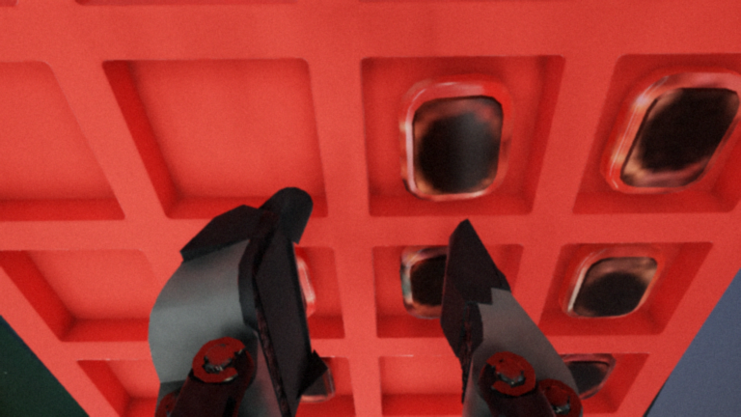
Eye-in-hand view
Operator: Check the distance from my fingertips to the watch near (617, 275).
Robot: 3.7 in
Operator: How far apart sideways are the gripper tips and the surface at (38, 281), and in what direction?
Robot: Left by 5.1 in
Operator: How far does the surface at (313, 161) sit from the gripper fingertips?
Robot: 1.4 in
